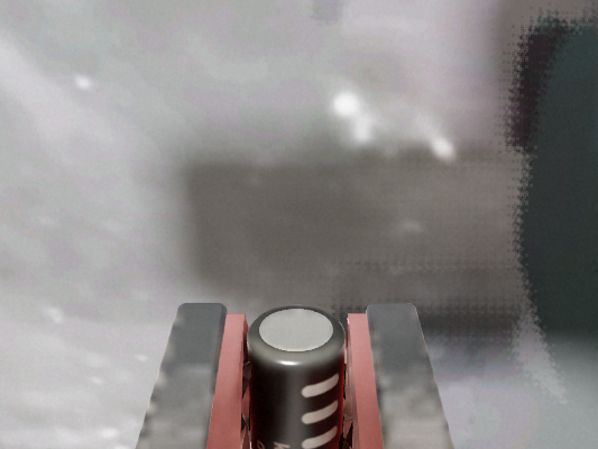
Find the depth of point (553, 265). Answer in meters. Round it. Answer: 0.18 meters.
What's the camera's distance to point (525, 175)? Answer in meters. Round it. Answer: 0.17 meters.
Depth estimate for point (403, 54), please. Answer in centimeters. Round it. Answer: 15 centimeters.
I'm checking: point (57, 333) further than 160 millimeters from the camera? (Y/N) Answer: Y.
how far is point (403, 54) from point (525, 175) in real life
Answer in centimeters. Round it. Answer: 4 centimeters.
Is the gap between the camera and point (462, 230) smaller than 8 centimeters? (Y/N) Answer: N.
